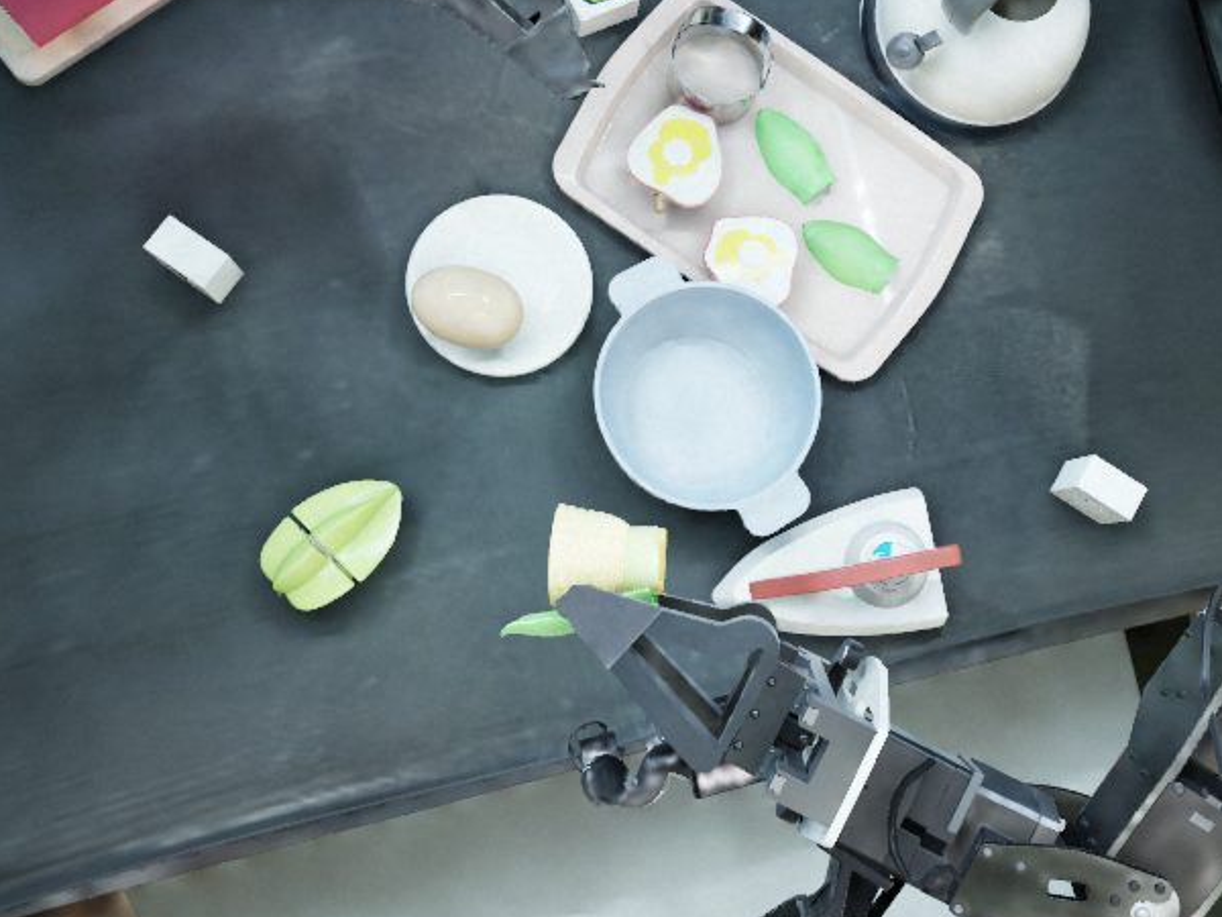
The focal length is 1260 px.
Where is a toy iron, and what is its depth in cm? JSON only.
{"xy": [889, 541], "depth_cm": 67.5}
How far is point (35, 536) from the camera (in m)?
0.645
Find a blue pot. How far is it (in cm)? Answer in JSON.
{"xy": [705, 406], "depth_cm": 70.1}
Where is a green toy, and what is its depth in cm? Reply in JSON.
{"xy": [347, 508], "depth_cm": 64.1}
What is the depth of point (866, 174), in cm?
73.1
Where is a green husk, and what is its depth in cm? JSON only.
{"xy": [868, 272], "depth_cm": 71.6}
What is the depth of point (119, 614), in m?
0.646
